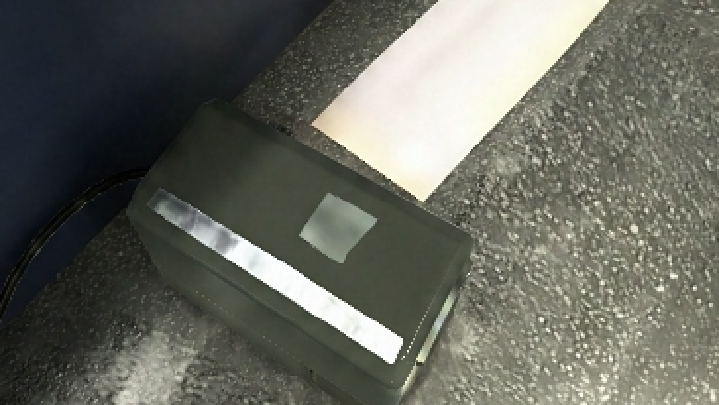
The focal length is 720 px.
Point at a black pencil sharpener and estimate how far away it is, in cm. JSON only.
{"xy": [232, 211], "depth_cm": 33.2}
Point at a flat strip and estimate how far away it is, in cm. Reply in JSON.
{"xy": [511, 16], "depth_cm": 48.5}
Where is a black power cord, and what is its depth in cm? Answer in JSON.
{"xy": [12, 282], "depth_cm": 37.7}
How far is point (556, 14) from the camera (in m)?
0.482
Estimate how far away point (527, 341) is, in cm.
39.3
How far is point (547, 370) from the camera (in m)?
0.386
